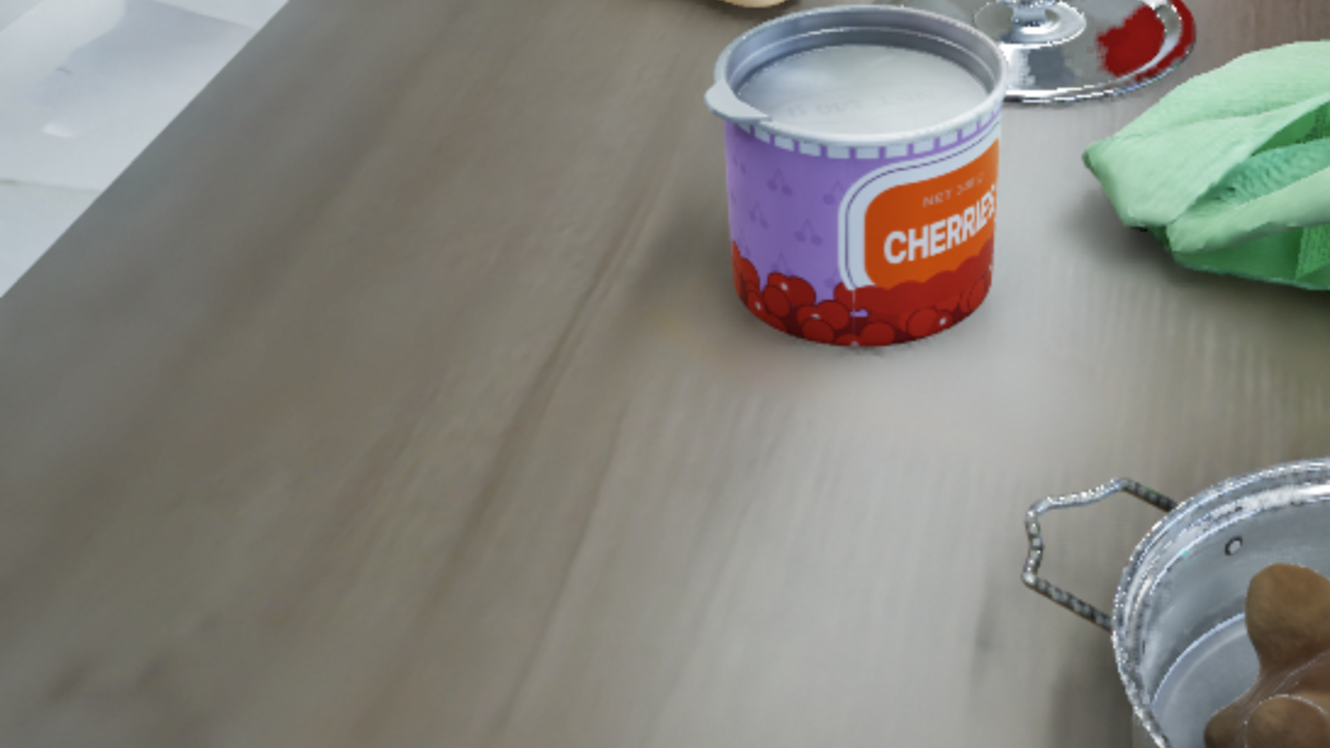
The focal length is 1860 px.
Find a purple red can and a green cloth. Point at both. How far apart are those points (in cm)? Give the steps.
Purple red can: at (929, 252), depth ≈ 41.2 cm
Green cloth: at (1328, 186), depth ≈ 40.7 cm
Gap across the image ≈ 8.8 cm
Depth gap = 41.2 - 40.7 = 0.5 cm
Total distance = √(gap across the image² + depth gap²) = √(8.8² + 0.5²) = 8.8 cm
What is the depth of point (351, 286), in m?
0.45
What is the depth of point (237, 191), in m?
0.49
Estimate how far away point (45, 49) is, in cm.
217.7
